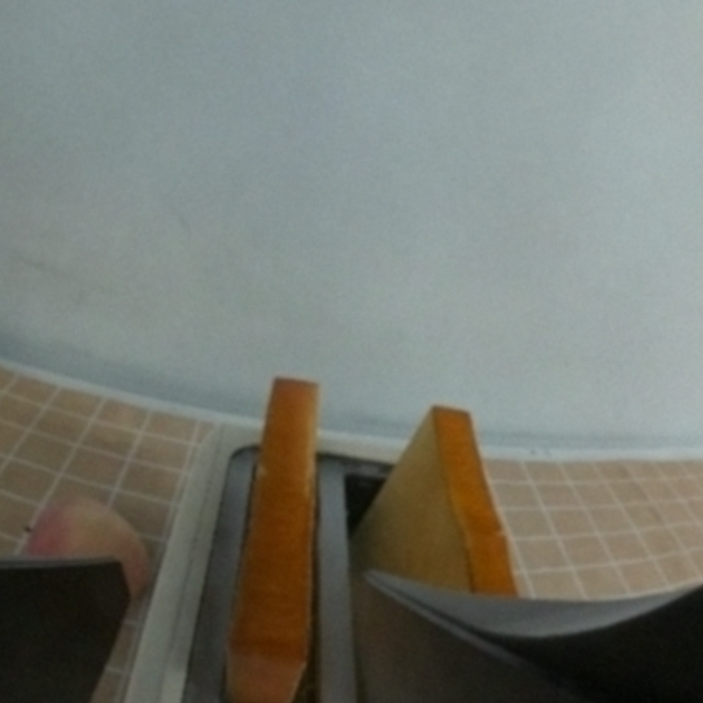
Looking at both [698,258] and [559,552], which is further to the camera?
[698,258]

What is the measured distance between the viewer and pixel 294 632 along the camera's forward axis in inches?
4.56

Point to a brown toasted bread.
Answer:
[266, 629]

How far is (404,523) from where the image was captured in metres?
0.198

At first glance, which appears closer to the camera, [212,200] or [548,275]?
[212,200]

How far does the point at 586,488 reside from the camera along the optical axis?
52.2cm

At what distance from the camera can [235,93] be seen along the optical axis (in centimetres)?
37.5

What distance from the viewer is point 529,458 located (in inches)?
22.07

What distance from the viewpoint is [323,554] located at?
0.200 meters

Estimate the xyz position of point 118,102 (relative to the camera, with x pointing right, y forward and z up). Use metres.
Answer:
(-0.193, 0.369, 0.197)

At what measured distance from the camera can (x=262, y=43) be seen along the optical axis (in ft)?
1.171

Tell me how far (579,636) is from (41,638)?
0.067 m

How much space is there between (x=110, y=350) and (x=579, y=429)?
0.512 meters

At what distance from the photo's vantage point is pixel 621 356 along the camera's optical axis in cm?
53.5

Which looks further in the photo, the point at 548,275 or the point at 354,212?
the point at 548,275

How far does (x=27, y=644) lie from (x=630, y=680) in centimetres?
6.8

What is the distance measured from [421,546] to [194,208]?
0.343m

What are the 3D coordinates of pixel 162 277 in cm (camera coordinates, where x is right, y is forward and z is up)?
(-16.8, 44.8, 6.2)
